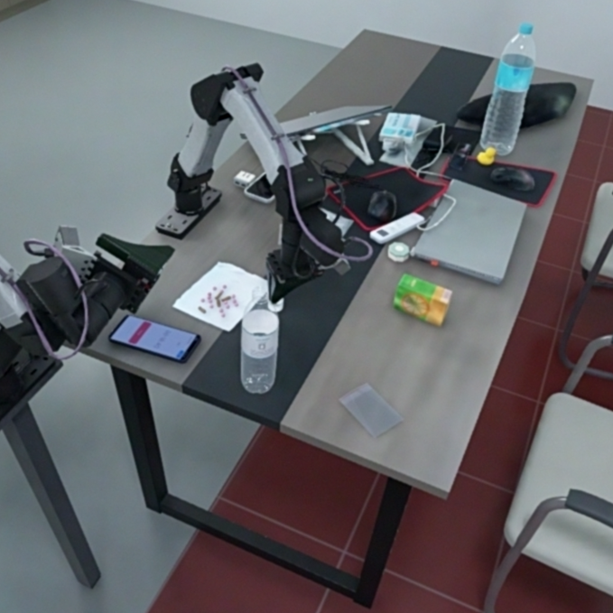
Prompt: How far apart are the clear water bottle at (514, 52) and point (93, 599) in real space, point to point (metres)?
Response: about 1.77 meters

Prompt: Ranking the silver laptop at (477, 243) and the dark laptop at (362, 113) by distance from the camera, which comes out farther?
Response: the dark laptop

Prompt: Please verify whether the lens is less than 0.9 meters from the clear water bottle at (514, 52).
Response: no

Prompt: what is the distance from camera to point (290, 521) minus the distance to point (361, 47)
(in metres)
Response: about -0.55 meters

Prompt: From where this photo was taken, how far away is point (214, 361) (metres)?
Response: about 1.19 meters

